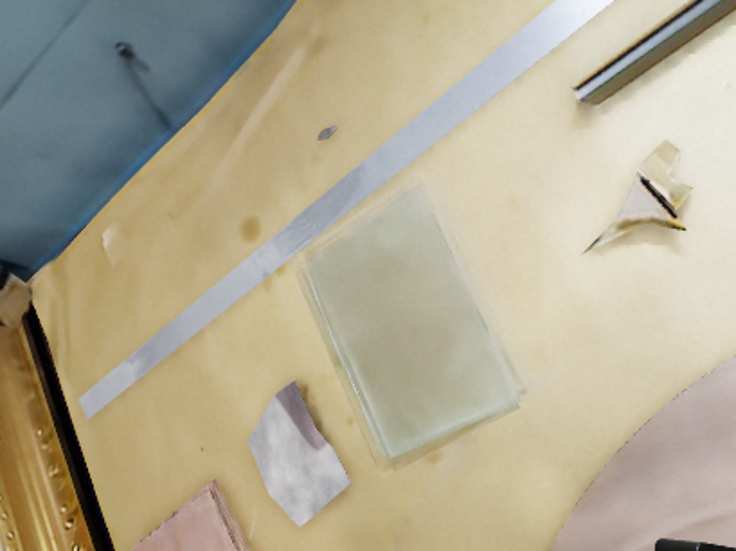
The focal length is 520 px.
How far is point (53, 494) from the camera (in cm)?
53.4
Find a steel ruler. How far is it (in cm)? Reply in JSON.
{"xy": [517, 49], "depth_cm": 37.3}
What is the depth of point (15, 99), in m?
0.441
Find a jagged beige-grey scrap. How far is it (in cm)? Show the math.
Position in the image: (661, 215)
Endpoints: (626, 197), (678, 230)
Apparent size = √((678 − 626)² + (230 − 197)²) = 62 px
Real size ≈ 3.8 cm
Depth = focal length × real size ÷ apparent size = 520 × 3.8 ÷ 62 = 31.9 cm
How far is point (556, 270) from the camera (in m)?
0.357
